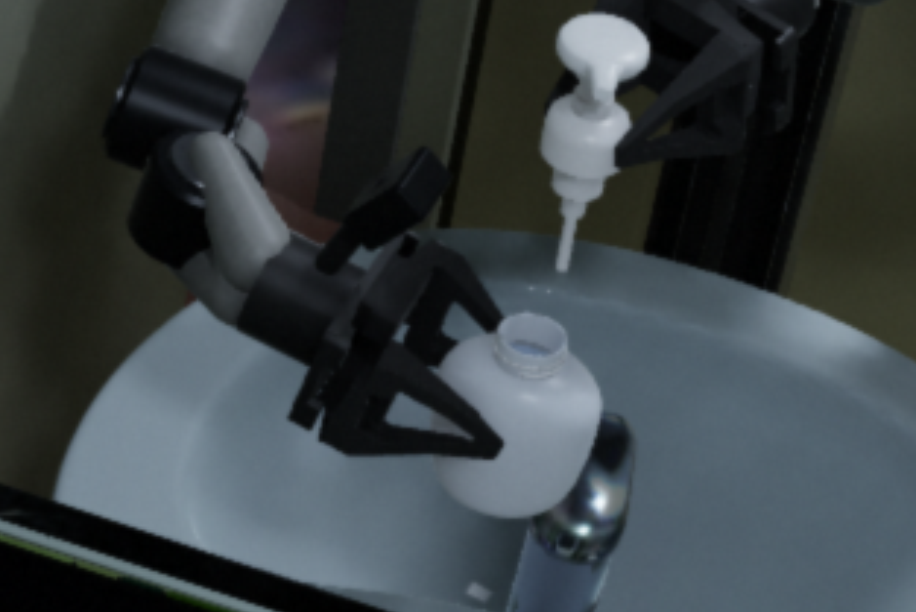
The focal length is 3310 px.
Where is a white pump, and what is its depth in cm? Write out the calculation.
Pixel: (566, 144)
Endpoints: (541, 132), (614, 150)
Span in pixels = sqrt((614 - 541)**2 + (150 - 132)**2) = 75 px
Real span ~ 3.6 cm
Depth = focal length * real span / span in pixels = 3310 * 3.6 / 75 = 158.9 cm
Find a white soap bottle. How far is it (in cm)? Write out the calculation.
Pixel: (528, 478)
Endpoints: (510, 517), (524, 313)
Span in pixels = sqrt((524 - 510)**2 + (517 - 313)**2) = 204 px
Real span ~ 10.4 cm
Depth = focal length * real span / span in pixels = 3310 * 10.4 / 204 = 168.7 cm
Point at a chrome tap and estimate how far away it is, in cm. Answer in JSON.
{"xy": [560, 595], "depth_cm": 174.9}
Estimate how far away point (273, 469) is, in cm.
195.9
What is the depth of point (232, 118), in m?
1.703
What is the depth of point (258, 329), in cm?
164.6
